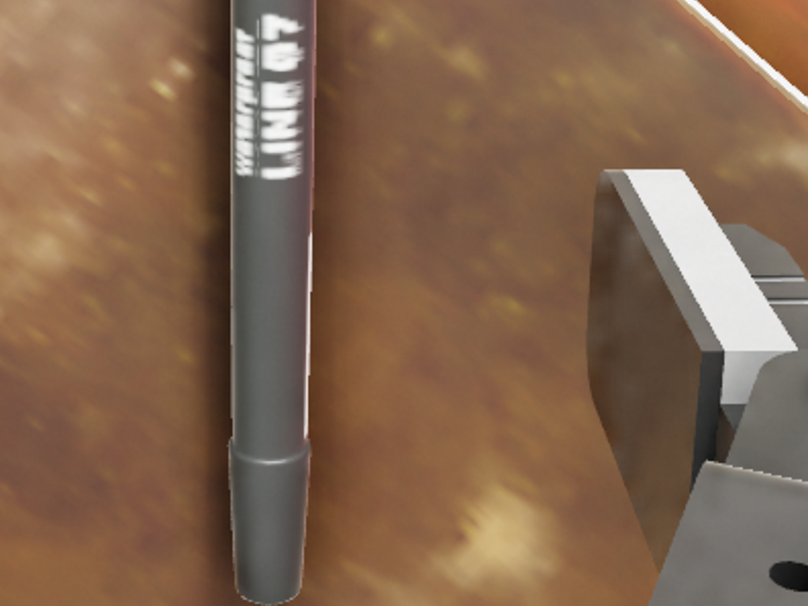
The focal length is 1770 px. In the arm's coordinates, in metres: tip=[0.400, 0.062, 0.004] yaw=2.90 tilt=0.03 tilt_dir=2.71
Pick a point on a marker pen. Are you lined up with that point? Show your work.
Marker pen: pixel (258, 256)
Spot straight below the gripper: (261, 56)
Offset right in the picture: about -0.001 m
Offset up in the picture: about -0.027 m
Picture right, in the arm's axes = (cos(yaw), sin(yaw)) = (cos(2.90), sin(2.90)) = (-0.971, 0.239)
Picture up, in the arm's axes = (-sin(yaw), cos(yaw)) = (-0.239, -0.971)
Move = offset right * picture right + offset up * picture up = -0.001 * (-0.971, 0.239) + (-0.027) * (-0.239, -0.971) = (0.007, 0.026) m
New position = tip + move = (0.400, 0.062) + (0.007, 0.026) = (0.407, 0.088) m
Length of the move = sqrt(0.007^2 + 0.026^2) = 0.027 m
Lined up (within 0.02 m)? 0.027 >= 0.02, so no
